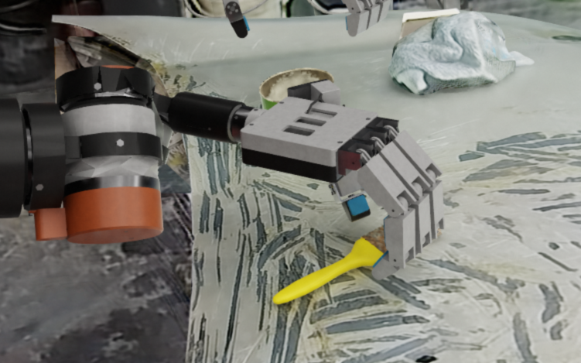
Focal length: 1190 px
Prompt: Please report the distance between the lens and the yellow handled paint brush at 367,254.
Response: 4.3 ft

Prompt: Distance of the spot at pixel 426,69 from the lens?
Response: 5.3 ft

Prompt: Relative to the camera, is the spot at pixel 555,49 nearer than the spot at pixel 578,204? Reply YES or NO.
Response: NO

